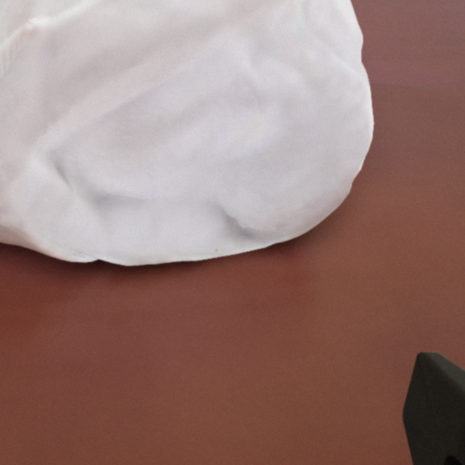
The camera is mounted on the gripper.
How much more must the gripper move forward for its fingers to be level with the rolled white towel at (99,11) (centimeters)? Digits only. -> 7.5
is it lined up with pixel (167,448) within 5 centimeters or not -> no
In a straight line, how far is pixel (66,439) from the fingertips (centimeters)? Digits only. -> 9.1
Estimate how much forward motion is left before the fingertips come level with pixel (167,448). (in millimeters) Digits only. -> 51
